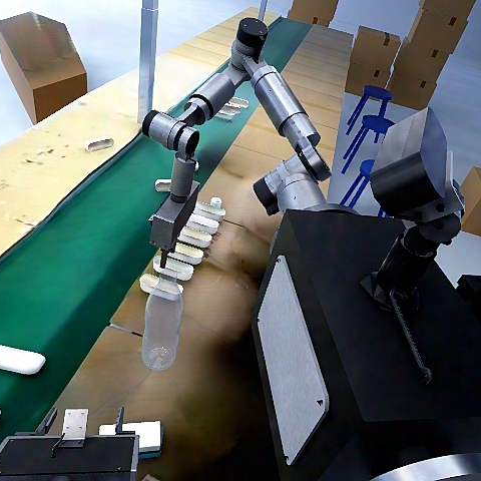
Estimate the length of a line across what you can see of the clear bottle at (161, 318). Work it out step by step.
Physical span: about 6.8 cm
Endpoints: (145, 317), (181, 321)
Span in pixels = sqrt((181 - 145)^2 + (321 - 317)^2) = 36 px
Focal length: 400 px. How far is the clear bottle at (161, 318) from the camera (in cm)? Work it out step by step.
Depth = focal length * physical span / span in pixels = 400 * 6.8 / 36 = 75.6 cm
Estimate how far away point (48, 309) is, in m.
0.96
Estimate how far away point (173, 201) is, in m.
0.83
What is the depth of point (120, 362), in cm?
86.9
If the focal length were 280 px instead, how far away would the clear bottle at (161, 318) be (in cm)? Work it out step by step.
Depth = focal length * physical span / span in pixels = 280 * 6.8 / 36 = 52.9 cm
